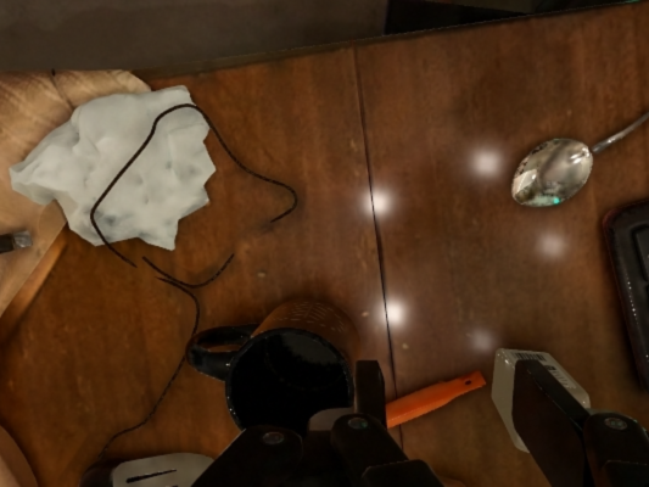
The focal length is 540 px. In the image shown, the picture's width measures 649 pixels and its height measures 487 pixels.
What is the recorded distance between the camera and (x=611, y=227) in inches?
15.18

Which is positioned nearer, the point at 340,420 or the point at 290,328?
the point at 340,420

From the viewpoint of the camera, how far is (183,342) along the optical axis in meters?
0.444

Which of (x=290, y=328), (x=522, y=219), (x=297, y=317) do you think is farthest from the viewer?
(x=522, y=219)

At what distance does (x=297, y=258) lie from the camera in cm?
42.6

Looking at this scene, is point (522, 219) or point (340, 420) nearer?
point (340, 420)

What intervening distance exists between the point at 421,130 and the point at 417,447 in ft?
0.821

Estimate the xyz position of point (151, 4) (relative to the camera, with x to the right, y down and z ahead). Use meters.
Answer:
(-0.381, -0.527, 1.189)

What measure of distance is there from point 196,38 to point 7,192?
85.8cm

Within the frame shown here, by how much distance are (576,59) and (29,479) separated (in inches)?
21.81

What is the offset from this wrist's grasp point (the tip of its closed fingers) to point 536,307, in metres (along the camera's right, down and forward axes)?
(0.125, 0.005, 0.244)

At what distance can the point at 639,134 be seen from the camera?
388mm

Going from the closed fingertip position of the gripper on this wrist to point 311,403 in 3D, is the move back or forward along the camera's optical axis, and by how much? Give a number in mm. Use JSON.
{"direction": "forward", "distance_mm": 244}

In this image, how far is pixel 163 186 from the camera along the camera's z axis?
16.42 inches

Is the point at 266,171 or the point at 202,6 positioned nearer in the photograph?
the point at 266,171

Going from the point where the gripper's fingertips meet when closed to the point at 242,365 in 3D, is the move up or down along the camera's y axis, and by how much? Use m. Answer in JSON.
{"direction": "down", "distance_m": 0.040}

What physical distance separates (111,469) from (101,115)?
11.18 inches

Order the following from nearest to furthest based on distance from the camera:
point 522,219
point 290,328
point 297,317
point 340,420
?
1. point 340,420
2. point 290,328
3. point 297,317
4. point 522,219

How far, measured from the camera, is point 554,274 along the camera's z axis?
0.405 m

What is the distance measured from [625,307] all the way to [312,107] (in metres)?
0.274

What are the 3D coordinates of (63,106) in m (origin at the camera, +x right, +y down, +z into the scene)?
(-0.207, -0.109, 0.429)

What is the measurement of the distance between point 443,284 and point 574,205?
0.368 ft

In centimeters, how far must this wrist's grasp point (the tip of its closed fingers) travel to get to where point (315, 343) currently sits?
26.6

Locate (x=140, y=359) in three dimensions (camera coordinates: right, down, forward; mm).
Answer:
(-153, 97, 450)

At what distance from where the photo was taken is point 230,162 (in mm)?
423

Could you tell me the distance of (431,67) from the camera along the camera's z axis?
0.398m

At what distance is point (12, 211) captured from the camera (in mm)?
437
